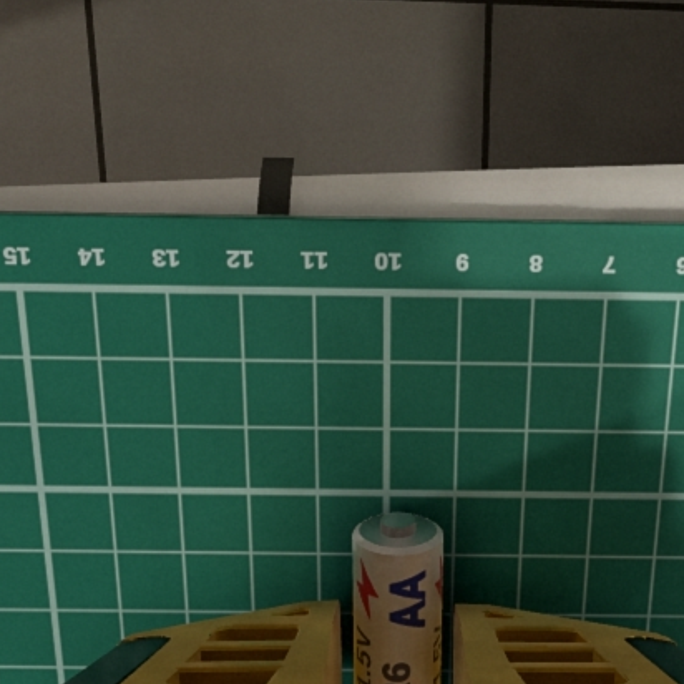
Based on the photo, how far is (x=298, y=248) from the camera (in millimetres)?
142

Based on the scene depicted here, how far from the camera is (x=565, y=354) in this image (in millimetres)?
144

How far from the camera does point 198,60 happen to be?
34.96 inches

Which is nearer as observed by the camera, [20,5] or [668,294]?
[668,294]

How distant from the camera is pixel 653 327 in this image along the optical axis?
143 mm

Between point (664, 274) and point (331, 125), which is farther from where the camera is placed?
point (331, 125)

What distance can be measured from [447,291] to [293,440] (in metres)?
0.031

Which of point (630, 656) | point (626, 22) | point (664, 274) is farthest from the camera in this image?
point (626, 22)

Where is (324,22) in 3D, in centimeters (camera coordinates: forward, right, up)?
(87.5, -1.4, 26.5)

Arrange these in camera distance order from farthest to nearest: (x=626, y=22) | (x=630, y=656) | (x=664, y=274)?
(x=626, y=22) → (x=664, y=274) → (x=630, y=656)

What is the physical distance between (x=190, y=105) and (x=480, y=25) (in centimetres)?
25.3

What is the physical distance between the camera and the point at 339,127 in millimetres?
898

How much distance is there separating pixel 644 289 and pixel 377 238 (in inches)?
1.47

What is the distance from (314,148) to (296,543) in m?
0.775

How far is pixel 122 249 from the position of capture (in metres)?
0.143

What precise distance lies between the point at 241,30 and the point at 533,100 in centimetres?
25.2

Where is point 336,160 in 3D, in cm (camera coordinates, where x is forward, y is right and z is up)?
(90.6, -0.5, 15.7)

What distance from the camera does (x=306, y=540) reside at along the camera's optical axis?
154 millimetres

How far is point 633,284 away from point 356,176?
1.66 inches

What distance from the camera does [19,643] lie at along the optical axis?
0.526 ft

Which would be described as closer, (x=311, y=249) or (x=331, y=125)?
(x=311, y=249)

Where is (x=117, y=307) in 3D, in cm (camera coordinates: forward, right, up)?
(14.5, -3.1, 0.5)

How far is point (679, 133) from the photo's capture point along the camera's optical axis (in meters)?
0.887
